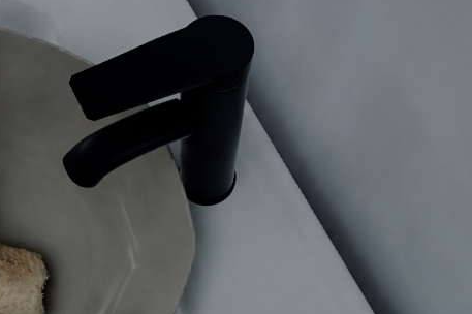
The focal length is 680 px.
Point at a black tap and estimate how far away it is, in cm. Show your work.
Location: (122, 84)
Endpoints: (83, 113), (252, 36)
Apparent size = sqrt((252 - 83)**2 + (113 - 36)**2) = 186 px
Actual size ~ 10.5 cm
Distance from the camera = focal length * actual size / apparent size = 680 * 10.5 / 186 = 38.4 cm
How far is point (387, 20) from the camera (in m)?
0.391
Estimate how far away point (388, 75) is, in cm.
41.2
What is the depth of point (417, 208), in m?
0.435
